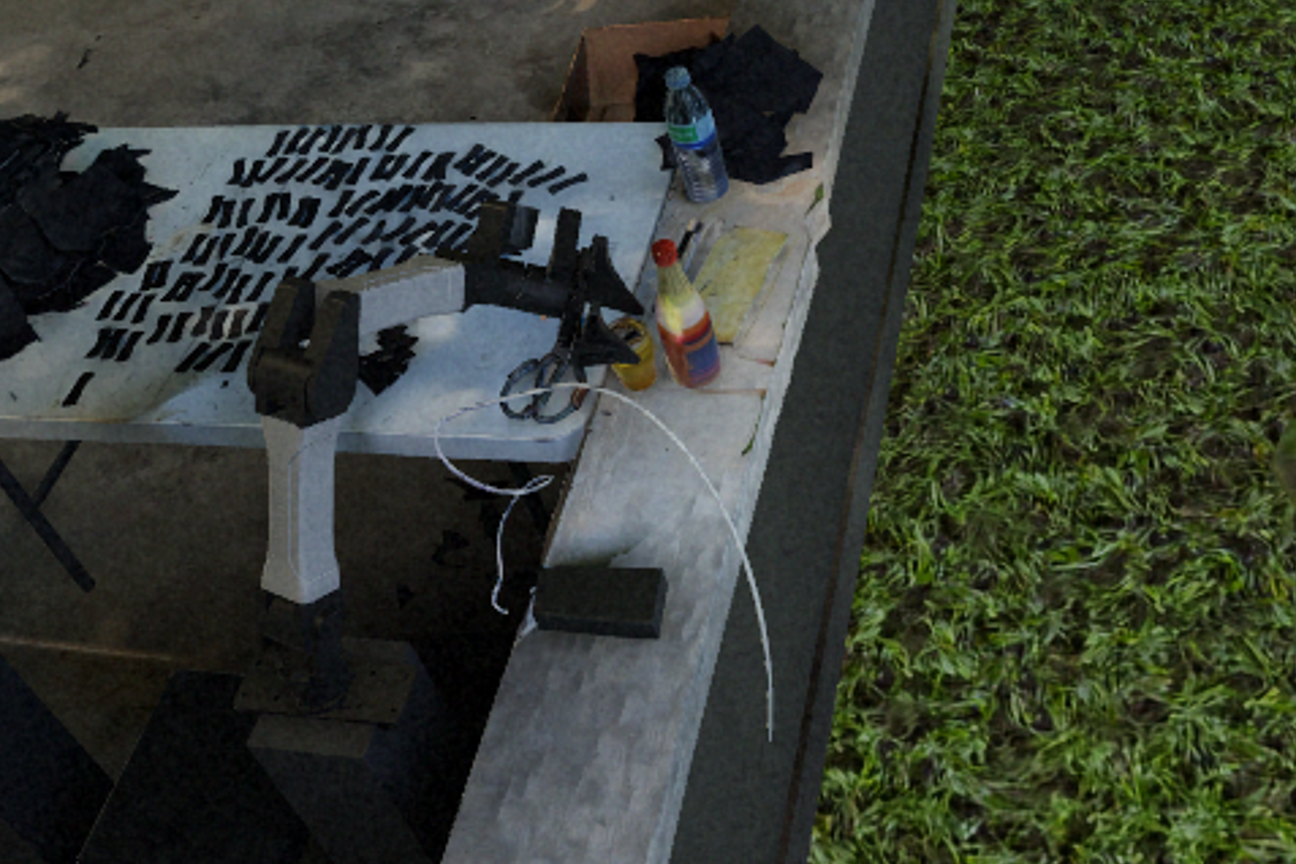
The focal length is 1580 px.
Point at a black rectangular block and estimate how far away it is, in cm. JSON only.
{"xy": [569, 601], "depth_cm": 168.2}
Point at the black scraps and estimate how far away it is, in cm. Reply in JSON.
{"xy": [743, 77], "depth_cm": 233.6}
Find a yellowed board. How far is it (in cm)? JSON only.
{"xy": [732, 286], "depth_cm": 203.4}
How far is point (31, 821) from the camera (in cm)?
204.6
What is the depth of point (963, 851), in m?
2.221
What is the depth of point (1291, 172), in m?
3.096
